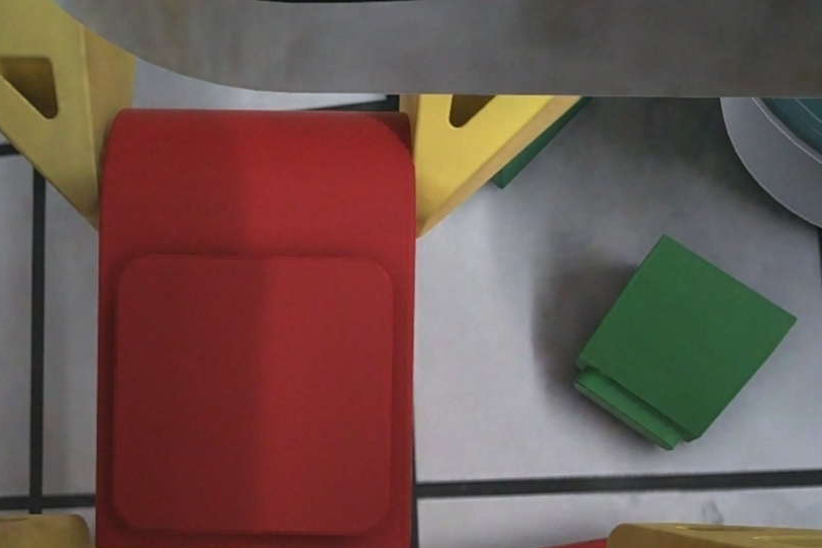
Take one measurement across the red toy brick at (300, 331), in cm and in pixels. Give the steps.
Real span ≈ 3.2 cm
Edges: (97, 328), (413, 333)
Span in pixels = √((413 - 97)² + (333 - 328)²) = 316 px
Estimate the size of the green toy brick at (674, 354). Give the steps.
Real span ≈ 4.0 cm
Edges: (627, 424), (730, 275)
Span in pixels = √((730 - 627)² + (424 - 275)²) = 181 px
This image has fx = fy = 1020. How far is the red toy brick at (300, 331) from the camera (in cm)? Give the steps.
Depth = focal length × real span / span in pixels = 1020 × 3.2 / 316 = 10.3 cm
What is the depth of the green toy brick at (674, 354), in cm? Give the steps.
Depth = focal length × real span / span in pixels = 1020 × 4.0 / 181 = 22.5 cm
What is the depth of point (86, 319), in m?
0.28
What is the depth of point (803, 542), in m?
0.09
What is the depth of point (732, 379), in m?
0.21
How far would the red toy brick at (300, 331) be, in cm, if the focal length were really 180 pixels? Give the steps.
Depth = focal length × real span / span in pixels = 180 × 3.2 / 316 = 1.8 cm
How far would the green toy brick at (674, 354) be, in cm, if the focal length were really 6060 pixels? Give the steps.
Depth = focal length × real span / span in pixels = 6060 × 4.0 / 181 = 133.9 cm
